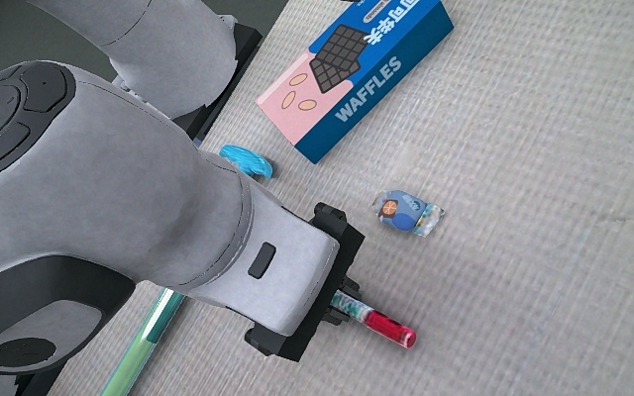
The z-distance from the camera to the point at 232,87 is 761 mm.
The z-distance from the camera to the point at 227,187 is 330 mm.
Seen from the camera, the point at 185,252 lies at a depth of 315 mm.
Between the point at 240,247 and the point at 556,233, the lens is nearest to the point at 240,247.
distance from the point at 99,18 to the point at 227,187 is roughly 405 mm
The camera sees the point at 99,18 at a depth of 631 mm.
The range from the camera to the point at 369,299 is 525 mm.
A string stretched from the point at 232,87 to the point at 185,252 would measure 482 mm.
